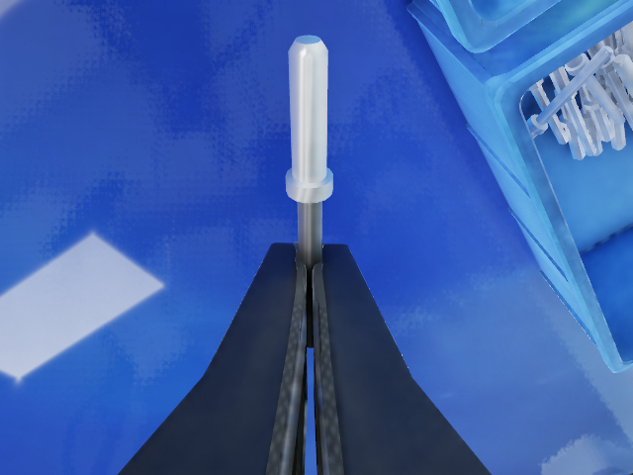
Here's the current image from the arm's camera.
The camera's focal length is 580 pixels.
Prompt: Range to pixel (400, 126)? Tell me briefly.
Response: 17.6 cm or so.

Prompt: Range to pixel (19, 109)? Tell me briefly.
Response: 14.6 cm or so.

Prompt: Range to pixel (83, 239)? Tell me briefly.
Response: 17.7 cm or so.

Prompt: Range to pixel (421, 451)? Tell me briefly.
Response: 4.7 cm or so.

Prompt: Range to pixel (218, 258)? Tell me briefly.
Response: 19.5 cm or so.

